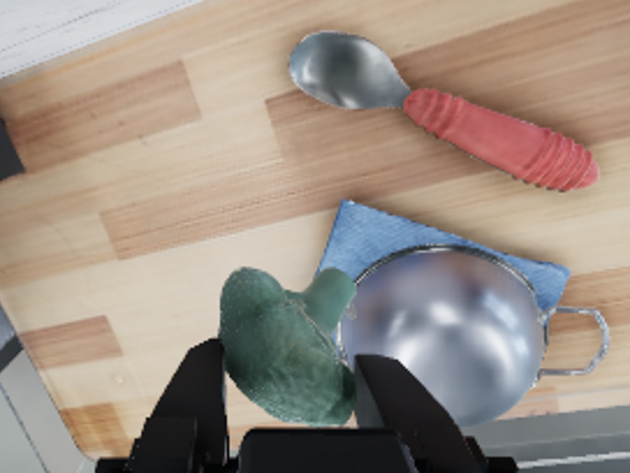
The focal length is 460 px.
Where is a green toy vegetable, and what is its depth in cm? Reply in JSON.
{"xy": [309, 379], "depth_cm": 12.7}
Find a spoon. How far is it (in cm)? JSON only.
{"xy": [350, 77], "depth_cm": 19.7}
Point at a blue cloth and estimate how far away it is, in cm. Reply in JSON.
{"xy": [355, 239], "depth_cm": 21.3}
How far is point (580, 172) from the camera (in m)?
0.18
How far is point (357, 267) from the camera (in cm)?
21.7
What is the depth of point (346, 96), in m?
0.20
